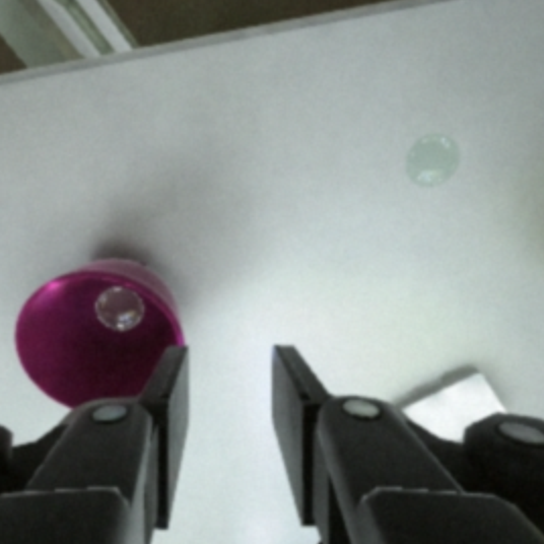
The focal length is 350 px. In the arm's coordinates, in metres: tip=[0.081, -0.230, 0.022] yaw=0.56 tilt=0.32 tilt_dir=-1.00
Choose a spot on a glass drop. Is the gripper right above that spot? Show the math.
Glass drop: pixel (439, 163)
Going straight down, the gripper lands at: (226, 288)
Error right in the image ≈ 0.076 m
Error up in the image ≈ 0.054 m
Image right, in the arm's axes = (cos(yaw), sin(yaw)) = (cos(0.56), sin(0.56)) = (0.847, 0.531)
Image up, in the arm's axes = (-sin(yaw), cos(yaw)) = (-0.531, 0.847)
Move = error right × image right + error up × image up = 0.076 × (0.847, 0.531) + 0.054 × (-0.531, 0.847) = (0.036, 0.086) m
Target = tip + move = (0.081, -0.230) + (0.036, 0.086) = (0.117, -0.144) m
Length of the move = √(0.036² + 0.086²) = 0.093 m
Lined up (within 0.02 m)? 0.093 ≥ 0.02, so no
